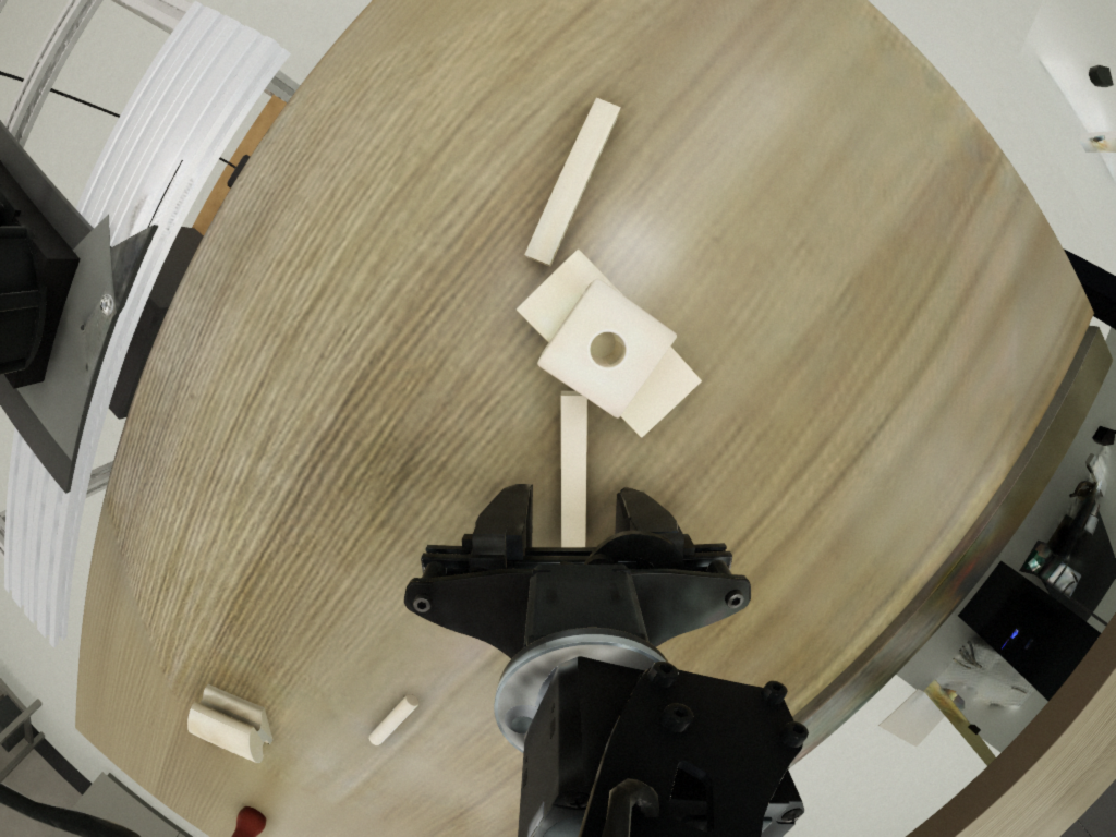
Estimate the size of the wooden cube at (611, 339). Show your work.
Real size ≈ 3.0 cm
Edges: (576, 391), (636, 305)
Apparent size = sqrt((636 - 576)^2 + (391 - 305)^2) = 105 px
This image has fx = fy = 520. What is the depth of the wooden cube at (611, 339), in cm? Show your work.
Distance = focal length * real size / apparent size = 520 * 3.0 / 105 = 14.9 cm
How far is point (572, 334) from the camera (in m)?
0.143
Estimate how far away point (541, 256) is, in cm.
18.6
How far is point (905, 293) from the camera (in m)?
0.196
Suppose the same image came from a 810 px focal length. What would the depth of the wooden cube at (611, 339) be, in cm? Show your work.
Distance = focal length * real size / apparent size = 810 * 3.0 / 105 = 23.1 cm
